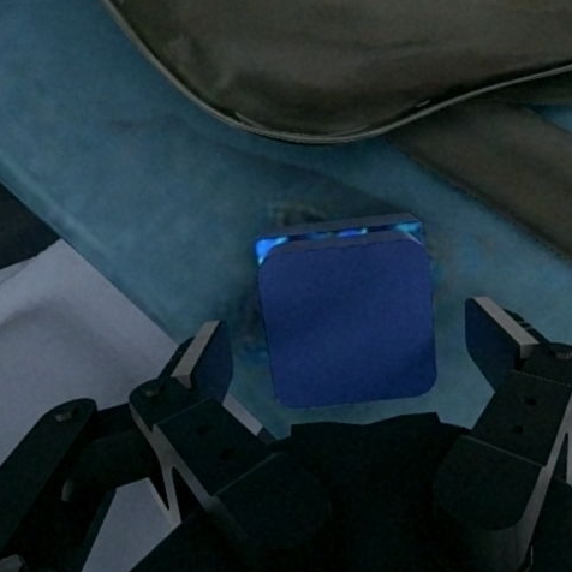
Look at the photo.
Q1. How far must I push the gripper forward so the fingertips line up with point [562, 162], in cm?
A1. 2.6 centimeters

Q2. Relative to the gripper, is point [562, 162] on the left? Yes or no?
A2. No

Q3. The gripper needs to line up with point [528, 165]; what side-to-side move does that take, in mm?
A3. Right 75 millimeters

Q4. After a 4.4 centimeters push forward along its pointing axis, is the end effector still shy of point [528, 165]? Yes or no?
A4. No

